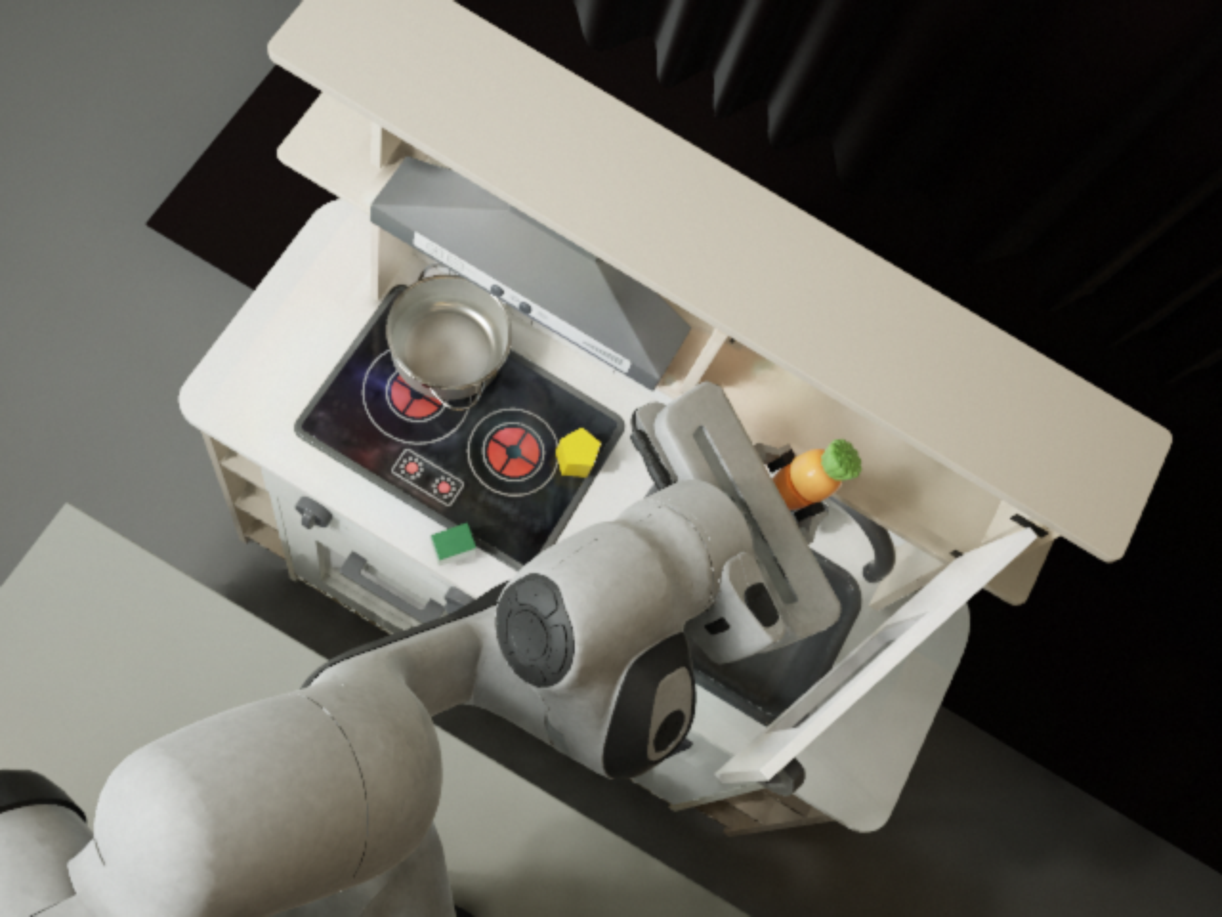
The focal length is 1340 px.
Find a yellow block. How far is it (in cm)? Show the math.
Pixel: (581, 459)
Endpoints: (569, 475), (584, 430)
Apparent span = √((584 - 569)² + (475 - 430)²) = 47 px
Real span ≈ 4.8 cm
Depth = focal length · real span / apparent span = 1340 · 4.8 / 47 = 136.9 cm
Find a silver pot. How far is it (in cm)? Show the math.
Pixel: (428, 350)
Endpoints: (392, 305), (498, 369)
Apparent span = √((498 - 392)² + (369 - 305)²) = 124 px
Real span ≈ 12.0 cm
Depth = focal length · real span / apparent span = 1340 · 12.0 / 124 = 129.7 cm
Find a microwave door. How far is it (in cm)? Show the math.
Pixel: (787, 734)
Endpoints: (756, 781), (1034, 533)
Apparent span = √((1034 - 756)² + (781 - 533)²) = 373 px
Real span ≈ 27.4 cm
Depth = focal length · real span / apparent span = 1340 · 27.4 / 373 = 98.4 cm
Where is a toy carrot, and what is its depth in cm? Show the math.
Pixel: (816, 474)
Endpoints: (807, 451), (830, 496)
Apparent span = √((830 - 807)² + (496 - 451)²) = 51 px
Real span ≈ 3.8 cm
Depth = focal length · real span / apparent span = 1340 · 3.8 / 51 = 99.8 cm
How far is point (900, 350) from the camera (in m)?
0.99
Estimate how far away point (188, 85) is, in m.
2.01
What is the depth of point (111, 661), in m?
1.32
